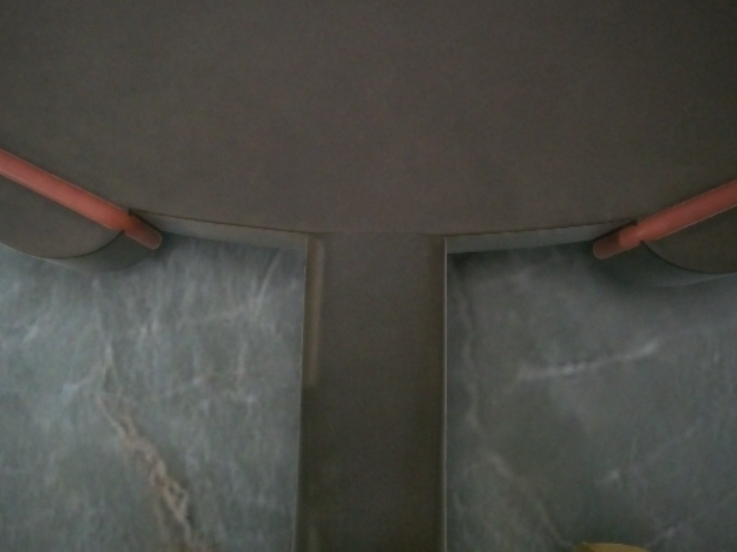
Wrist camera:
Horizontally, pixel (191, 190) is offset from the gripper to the left.
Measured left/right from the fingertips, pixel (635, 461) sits 5.3cm right.
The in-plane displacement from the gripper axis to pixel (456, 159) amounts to 2.3cm right and 5.3cm up.
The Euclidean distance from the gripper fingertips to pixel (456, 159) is 6.0cm.
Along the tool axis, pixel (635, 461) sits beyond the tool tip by 1.1cm.
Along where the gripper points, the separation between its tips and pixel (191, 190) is 1.5cm.
